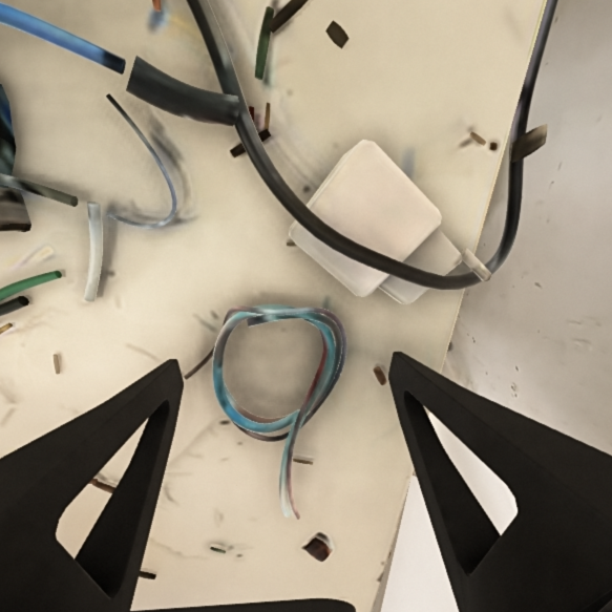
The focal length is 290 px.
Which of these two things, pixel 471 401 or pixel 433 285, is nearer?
pixel 471 401

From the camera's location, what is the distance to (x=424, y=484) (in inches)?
3.78

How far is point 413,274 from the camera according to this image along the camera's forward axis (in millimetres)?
99

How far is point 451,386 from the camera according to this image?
84 millimetres

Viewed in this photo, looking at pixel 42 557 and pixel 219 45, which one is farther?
pixel 219 45

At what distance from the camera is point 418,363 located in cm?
10.1

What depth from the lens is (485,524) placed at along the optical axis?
0.283 feet

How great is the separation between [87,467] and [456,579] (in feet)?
0.319

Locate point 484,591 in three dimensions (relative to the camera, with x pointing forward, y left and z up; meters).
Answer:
(0.072, -0.041, -0.066)

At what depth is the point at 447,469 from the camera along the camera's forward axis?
0.094 meters

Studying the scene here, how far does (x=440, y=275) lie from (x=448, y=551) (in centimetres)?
8.2

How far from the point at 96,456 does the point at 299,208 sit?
0.261 feet

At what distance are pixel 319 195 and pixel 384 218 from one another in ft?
0.071

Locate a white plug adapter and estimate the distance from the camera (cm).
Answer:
(398,215), 9.2 cm

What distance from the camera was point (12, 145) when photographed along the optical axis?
0.093 m

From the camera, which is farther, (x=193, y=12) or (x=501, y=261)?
(x=501, y=261)

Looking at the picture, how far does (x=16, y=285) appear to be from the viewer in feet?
0.347

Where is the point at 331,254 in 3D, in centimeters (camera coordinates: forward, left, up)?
(9.9, -0.9, 1.8)
